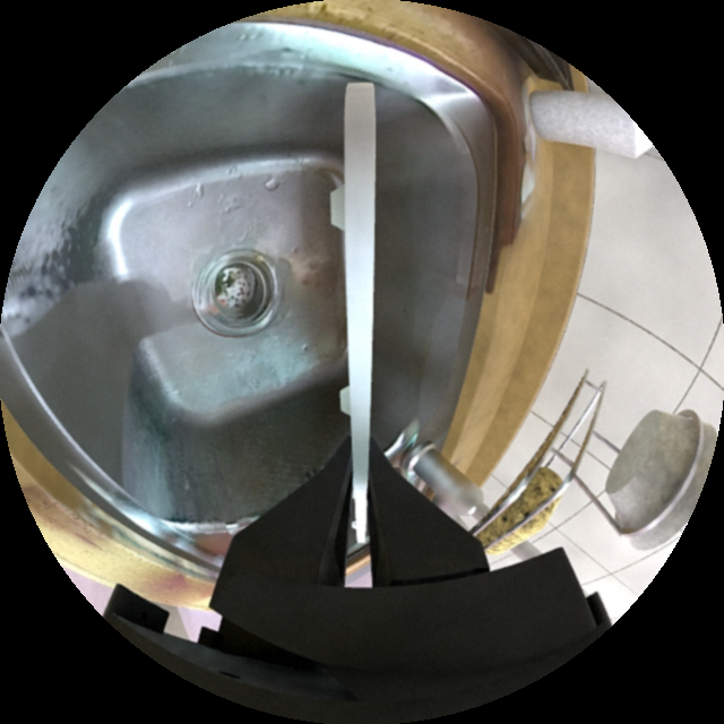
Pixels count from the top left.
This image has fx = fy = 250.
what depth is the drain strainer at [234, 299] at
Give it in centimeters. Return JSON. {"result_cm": 30.7}
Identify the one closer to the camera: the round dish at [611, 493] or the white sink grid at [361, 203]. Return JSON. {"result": "white sink grid"}
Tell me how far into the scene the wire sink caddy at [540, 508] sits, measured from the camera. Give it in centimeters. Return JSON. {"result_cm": 9.8}
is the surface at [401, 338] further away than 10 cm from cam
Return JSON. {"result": true}
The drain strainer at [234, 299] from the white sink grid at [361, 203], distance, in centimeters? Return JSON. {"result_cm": 32.5}
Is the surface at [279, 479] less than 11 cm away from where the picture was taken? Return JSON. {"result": false}
